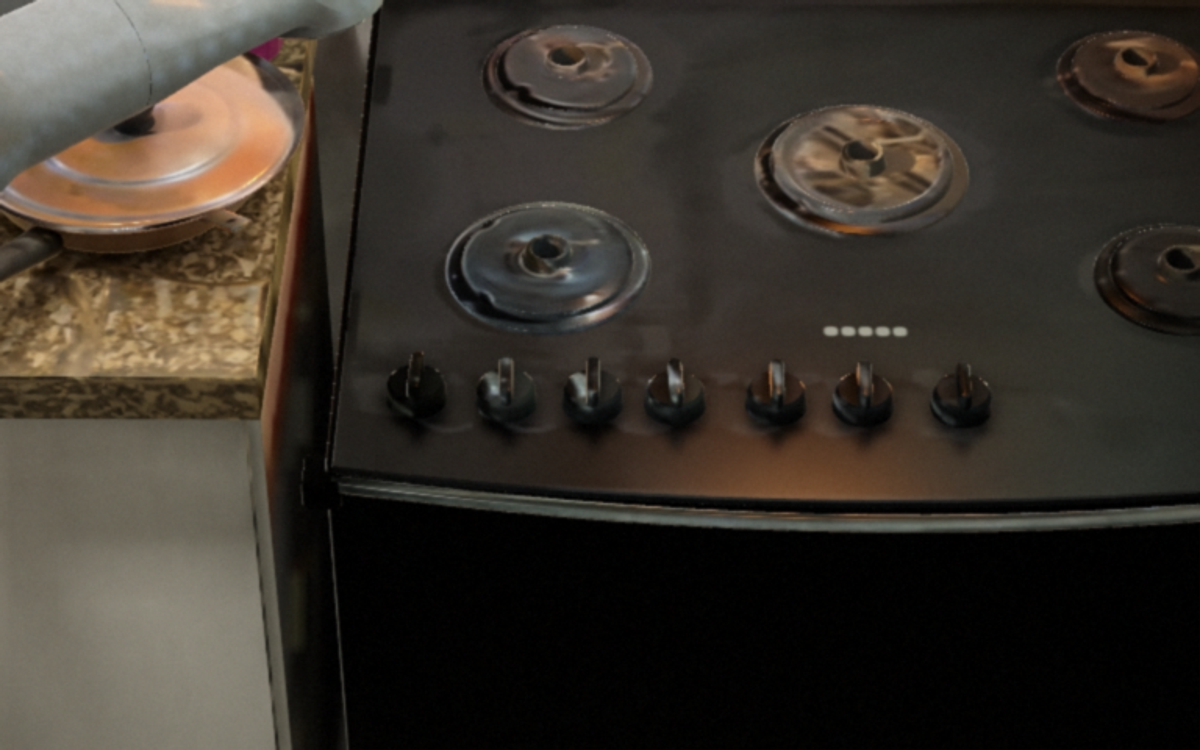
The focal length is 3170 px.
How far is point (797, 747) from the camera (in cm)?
247.6
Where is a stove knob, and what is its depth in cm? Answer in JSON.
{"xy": [410, 386], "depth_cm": 229.9}
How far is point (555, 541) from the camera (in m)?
2.326
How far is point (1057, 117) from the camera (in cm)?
258.7
